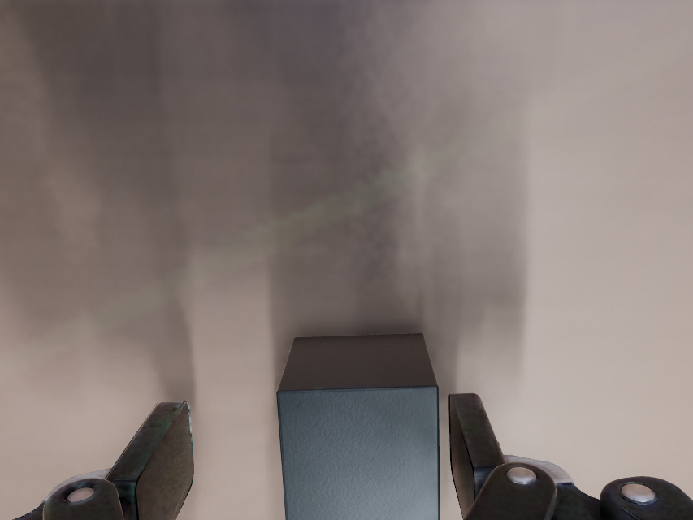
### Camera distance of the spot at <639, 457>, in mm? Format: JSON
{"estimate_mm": 174}

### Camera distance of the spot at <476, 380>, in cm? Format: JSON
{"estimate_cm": 17.1}

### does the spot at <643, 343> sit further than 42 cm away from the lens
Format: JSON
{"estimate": false}

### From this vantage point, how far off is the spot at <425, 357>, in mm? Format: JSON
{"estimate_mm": 150}

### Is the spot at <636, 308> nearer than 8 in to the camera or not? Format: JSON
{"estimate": true}

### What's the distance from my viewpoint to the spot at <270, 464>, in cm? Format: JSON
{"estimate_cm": 17.8}

